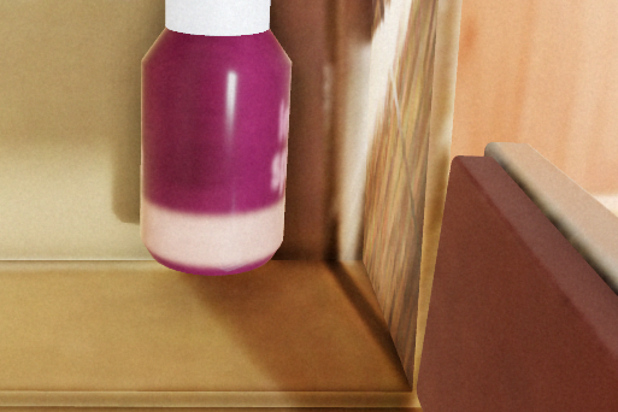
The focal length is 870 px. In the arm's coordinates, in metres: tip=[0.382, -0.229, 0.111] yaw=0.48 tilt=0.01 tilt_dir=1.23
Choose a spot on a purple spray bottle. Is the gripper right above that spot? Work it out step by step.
Purple spray bottle: pixel (240, 166)
Where the gripper would land: (203, 43)
Error right in the image ≈ 0.008 m
Error up in the image ≈ -0.023 m
Image right, in the arm's axes = (cos(yaw), sin(yaw)) = (cos(0.48), sin(0.48)) = (0.887, 0.462)
Image up, in the arm's axes = (-sin(yaw), cos(yaw)) = (-0.462, 0.887)
Move = error right · image right + error up · image up = 0.008 · (0.887, 0.462) + (-0.023) · (-0.462, 0.887) = (0.018, -0.017) m
Goal = tip + move = (0.382, -0.229) + (0.018, -0.017) = (0.400, -0.246) m
Distance to move = √(0.018² + (-0.017)²) = 0.025 m
Lined up (within 0.02 m)? 0.025 ≥ 0.02, so no
